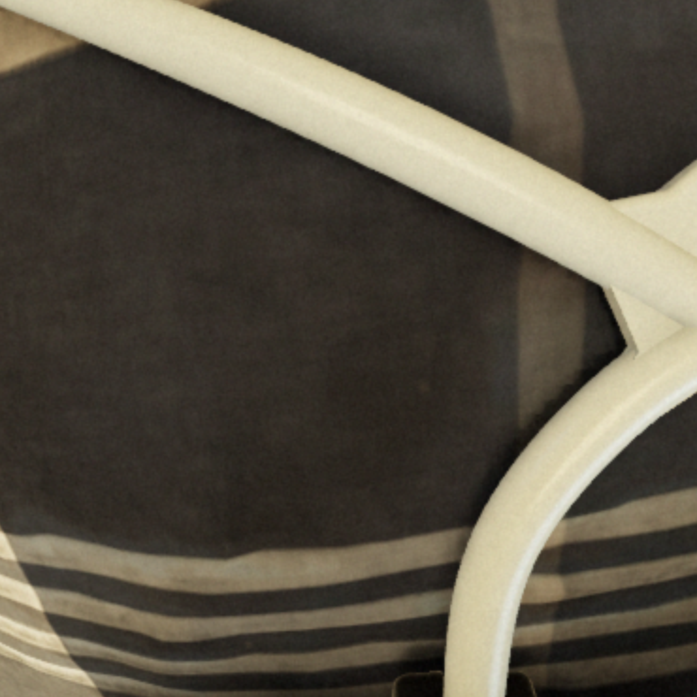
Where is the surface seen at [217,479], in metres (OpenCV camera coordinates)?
(-0.015, 0.015, 0.066)

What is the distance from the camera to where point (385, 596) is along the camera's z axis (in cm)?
7.2

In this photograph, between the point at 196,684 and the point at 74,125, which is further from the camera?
the point at 196,684

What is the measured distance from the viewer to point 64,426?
0.212 ft

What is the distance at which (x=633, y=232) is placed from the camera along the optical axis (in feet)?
0.15

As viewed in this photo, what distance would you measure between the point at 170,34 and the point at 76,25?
0.01 metres

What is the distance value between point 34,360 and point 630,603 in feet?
0.27

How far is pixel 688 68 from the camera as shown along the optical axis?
0.04m

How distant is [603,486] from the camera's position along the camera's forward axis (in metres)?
0.06

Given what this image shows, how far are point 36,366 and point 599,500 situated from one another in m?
0.07

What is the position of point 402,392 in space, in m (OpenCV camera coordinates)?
(0.005, 0.004, 0.061)

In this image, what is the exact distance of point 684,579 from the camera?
0.07 metres

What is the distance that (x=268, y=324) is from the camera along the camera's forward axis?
0.199 feet

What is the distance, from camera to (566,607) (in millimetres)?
74

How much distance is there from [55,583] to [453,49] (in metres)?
0.09

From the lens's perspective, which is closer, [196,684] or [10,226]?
[10,226]

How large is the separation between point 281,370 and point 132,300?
0.057 feet

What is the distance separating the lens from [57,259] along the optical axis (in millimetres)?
60

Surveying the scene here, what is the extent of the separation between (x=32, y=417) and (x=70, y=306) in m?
0.01

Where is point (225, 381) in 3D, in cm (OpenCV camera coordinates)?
(-1.3, 0.4, 6.3)

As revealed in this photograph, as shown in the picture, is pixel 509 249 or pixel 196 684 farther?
pixel 196 684
